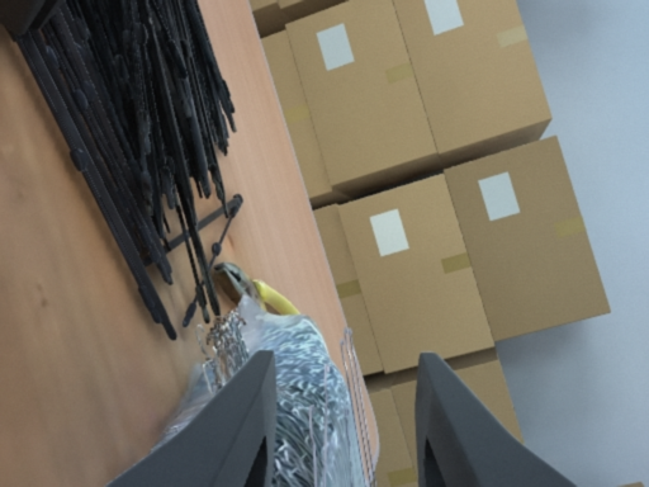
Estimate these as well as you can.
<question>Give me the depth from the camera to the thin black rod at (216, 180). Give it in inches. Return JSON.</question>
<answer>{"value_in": 15.8}</answer>
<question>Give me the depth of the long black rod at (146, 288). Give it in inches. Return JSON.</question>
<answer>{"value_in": 13.2}</answer>
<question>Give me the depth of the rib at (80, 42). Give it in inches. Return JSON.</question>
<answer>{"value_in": 13.1}</answer>
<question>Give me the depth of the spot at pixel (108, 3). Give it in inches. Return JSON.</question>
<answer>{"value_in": 13.9}</answer>
